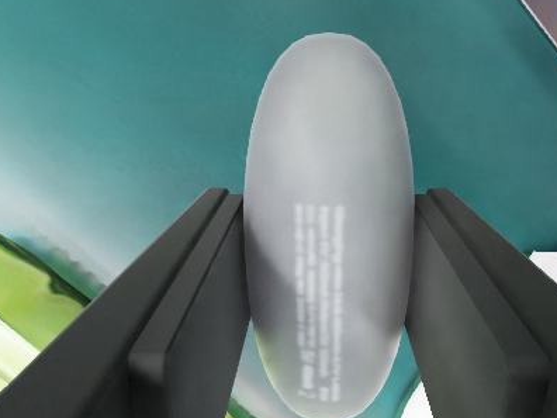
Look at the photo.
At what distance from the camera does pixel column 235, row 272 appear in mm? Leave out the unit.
62
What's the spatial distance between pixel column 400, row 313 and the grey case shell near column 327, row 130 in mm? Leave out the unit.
30
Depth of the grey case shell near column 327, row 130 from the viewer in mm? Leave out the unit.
53
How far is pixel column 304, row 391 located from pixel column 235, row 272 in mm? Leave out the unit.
23
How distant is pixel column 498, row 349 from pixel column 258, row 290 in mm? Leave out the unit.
36
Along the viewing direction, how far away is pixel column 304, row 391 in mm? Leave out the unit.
66
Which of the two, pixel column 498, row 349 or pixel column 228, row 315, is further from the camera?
pixel column 228, row 315
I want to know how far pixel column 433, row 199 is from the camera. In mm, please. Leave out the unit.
64
